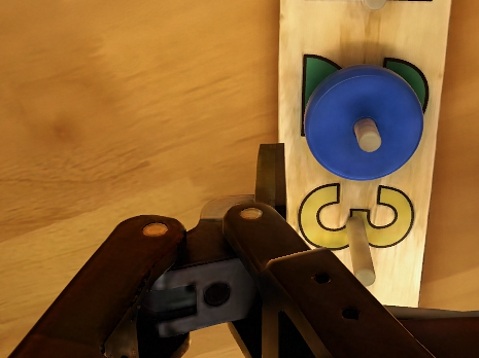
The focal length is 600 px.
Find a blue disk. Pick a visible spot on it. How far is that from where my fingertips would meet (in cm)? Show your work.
Where the fingertips would meet: pixel (382, 171), depth ≈ 17.1 cm
Blue disk: pixel (326, 115), depth ≈ 18.8 cm
Forward = object depth − fingertip depth = 18.8 − 17.1 = 1.7 cm
Right of the fingertips ≈ -1.5 cm
Down from the fingertips ≈ -1.6 cm
Total distance = √(forward² + right² + down²) = √(1.7² + (-1.5)² + (-1.6)²) = 2.8 cm
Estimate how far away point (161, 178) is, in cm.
21.8
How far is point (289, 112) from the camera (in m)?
0.20
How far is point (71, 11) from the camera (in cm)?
19.6
